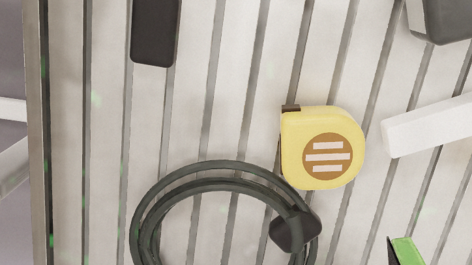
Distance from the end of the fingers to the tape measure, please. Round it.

5 in

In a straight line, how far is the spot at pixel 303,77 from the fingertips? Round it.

6 in

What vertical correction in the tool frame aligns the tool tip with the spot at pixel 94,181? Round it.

Down by 2 in

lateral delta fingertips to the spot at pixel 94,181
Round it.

Left by 6 in

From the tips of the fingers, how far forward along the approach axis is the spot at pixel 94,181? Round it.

6 in

